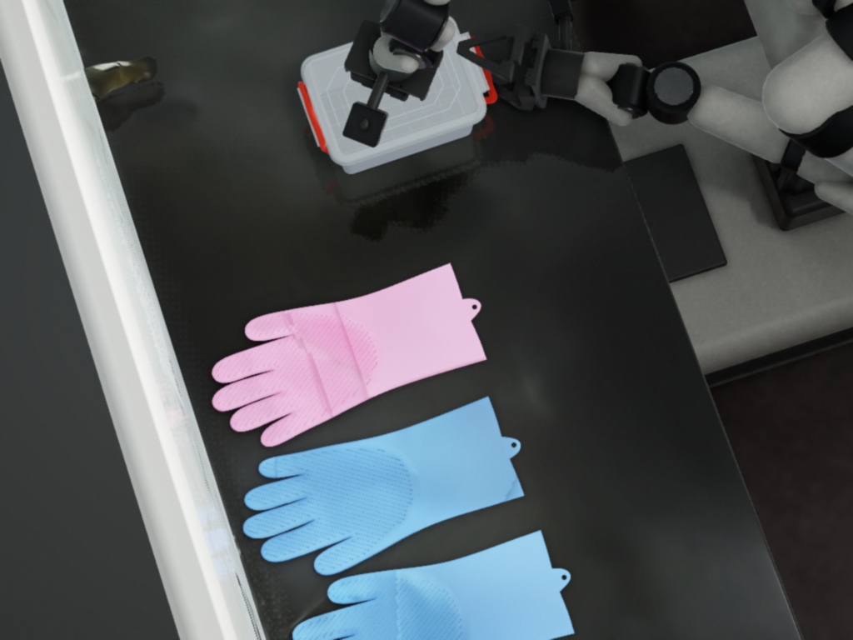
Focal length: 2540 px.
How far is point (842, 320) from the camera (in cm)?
377.6
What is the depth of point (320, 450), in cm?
302.4
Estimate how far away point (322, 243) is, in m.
3.094
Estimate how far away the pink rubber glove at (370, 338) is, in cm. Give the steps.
Physical span ~ 33.6 cm
Edge pixels: (212, 403), (470, 298)
Span in pixels = sqrt((470 - 212)**2 + (403 - 298)**2) = 279 px
Distance = focal length * physical span / span in pixels = 2540 * 33.6 / 279 = 305.9 cm
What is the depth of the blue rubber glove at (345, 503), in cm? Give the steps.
Physical span ~ 33.2 cm
Edge pixels: (244, 532), (513, 456)
Span in pixels = sqrt((513 - 244)**2 + (532 - 456)**2) = 280 px
Distance = focal length * physical span / span in pixels = 2540 * 33.2 / 280 = 301.2 cm
